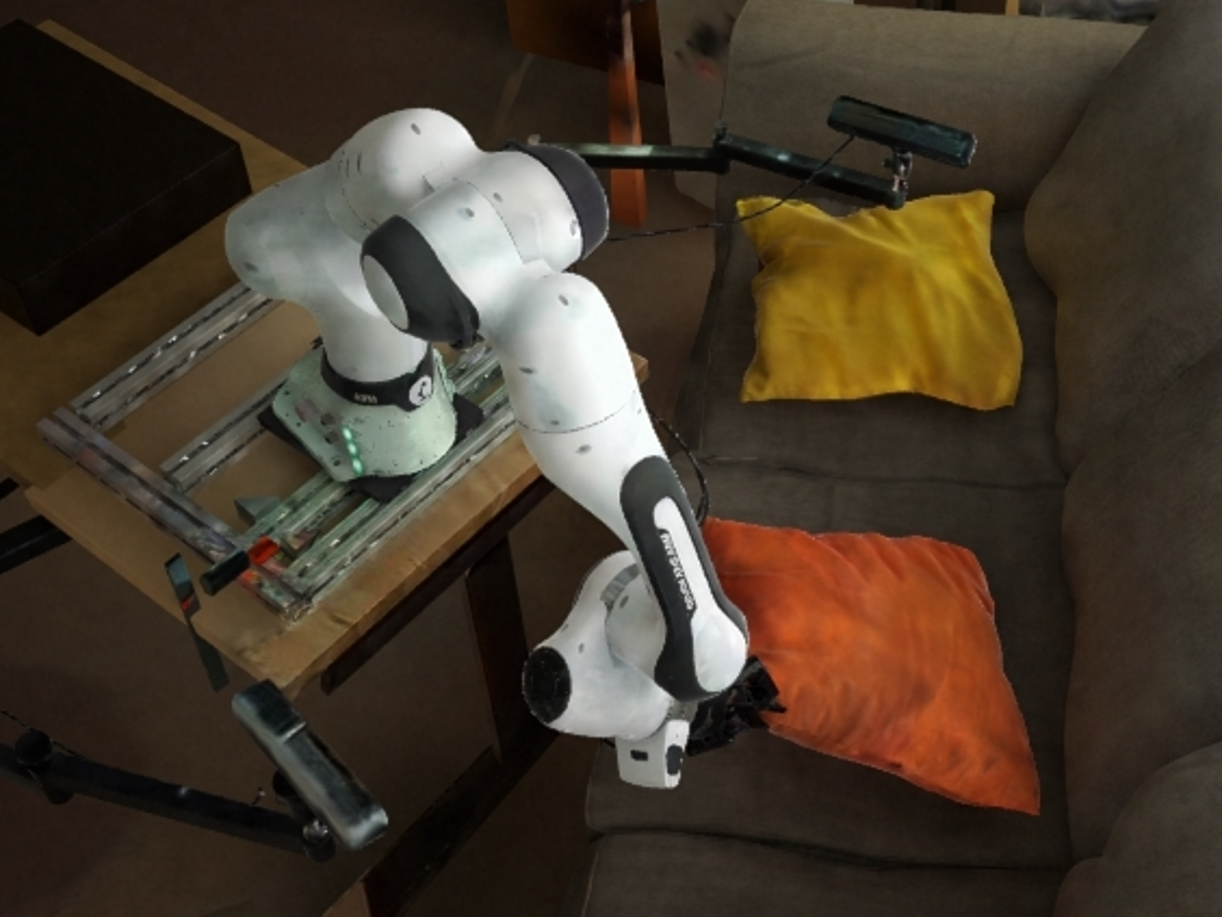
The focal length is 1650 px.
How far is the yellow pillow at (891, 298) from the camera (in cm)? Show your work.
True size: about 37.7 cm
Edge pixels: (754, 297), (1009, 300)
Apparent size = sqrt((1009 - 754)^2 + (300 - 297)^2) = 255 px
Depth = focal length * true size / apparent size = 1650 * 37.7 / 255 = 243.9 cm
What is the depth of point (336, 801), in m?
1.24
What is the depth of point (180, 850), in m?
2.51
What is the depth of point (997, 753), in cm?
186.9
